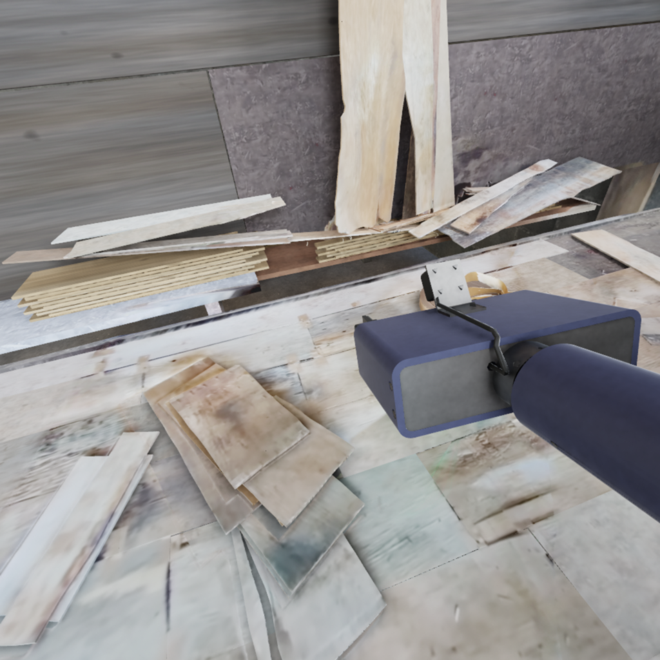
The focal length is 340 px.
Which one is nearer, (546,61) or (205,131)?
(205,131)

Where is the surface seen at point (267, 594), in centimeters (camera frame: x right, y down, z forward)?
(-5.0, 21.1, 26.7)

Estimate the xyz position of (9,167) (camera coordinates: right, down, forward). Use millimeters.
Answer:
(-506, -257, 529)

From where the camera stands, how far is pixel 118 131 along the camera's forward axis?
54.7 cm

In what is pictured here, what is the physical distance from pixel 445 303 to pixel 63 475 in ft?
1.47

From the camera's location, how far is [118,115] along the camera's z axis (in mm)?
535

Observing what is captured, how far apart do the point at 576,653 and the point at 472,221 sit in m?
0.64

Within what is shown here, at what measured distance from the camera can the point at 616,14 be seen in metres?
0.69

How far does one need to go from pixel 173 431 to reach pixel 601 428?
40.9 cm

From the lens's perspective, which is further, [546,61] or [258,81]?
[546,61]

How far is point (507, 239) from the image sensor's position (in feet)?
5.39

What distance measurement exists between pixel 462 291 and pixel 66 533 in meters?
0.42

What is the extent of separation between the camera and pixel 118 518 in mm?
334

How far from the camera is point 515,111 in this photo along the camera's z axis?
0.74 m

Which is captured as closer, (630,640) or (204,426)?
(630,640)

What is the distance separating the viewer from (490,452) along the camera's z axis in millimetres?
353

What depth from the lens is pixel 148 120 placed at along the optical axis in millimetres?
550
